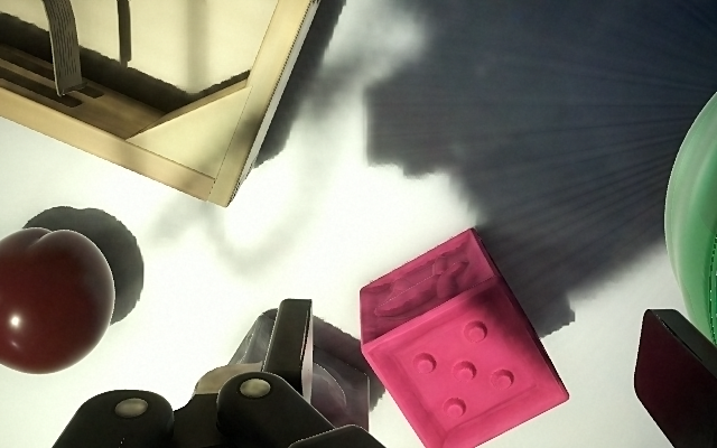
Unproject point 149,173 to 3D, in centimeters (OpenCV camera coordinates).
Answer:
(-6.5, -1.6, 22.1)

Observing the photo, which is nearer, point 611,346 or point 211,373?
point 211,373

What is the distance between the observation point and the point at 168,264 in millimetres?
288

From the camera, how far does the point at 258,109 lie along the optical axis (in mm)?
215

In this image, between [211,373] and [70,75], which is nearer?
[211,373]

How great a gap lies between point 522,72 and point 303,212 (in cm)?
10.0

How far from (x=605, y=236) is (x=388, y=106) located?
0.334 feet

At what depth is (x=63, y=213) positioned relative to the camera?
0.281 m

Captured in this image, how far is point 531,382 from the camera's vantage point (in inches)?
9.70

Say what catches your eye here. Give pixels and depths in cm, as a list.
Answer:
- pink block (449, 344): 24.2 cm

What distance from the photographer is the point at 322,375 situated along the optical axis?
0.913ft

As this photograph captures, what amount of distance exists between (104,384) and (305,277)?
10.1 cm

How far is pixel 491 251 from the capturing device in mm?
285

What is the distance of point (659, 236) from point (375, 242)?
114mm

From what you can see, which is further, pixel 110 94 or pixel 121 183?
pixel 121 183

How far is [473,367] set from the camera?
24.3cm

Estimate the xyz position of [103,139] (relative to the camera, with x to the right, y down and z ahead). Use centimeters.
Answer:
(-7.9, -2.6, 21.8)

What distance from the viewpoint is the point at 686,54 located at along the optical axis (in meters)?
0.261
